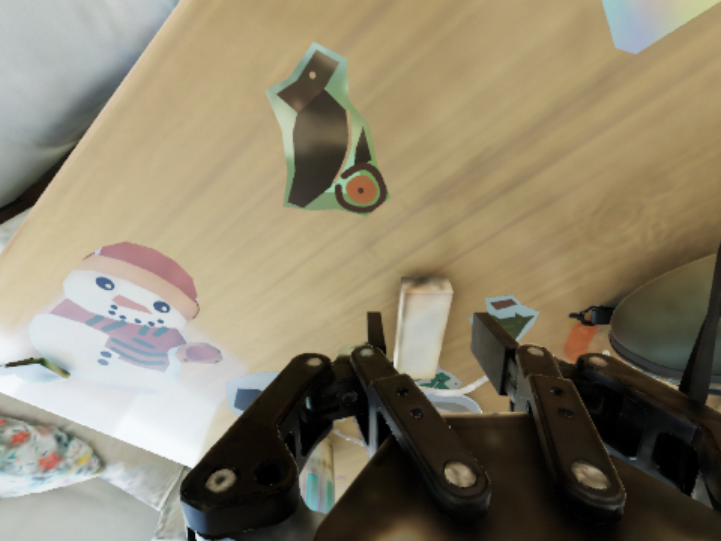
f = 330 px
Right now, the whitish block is 0.028 metres from the gripper tips.
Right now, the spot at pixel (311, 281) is 0.068 metres from the gripper tips.
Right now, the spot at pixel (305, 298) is 0.072 metres from the gripper tips.
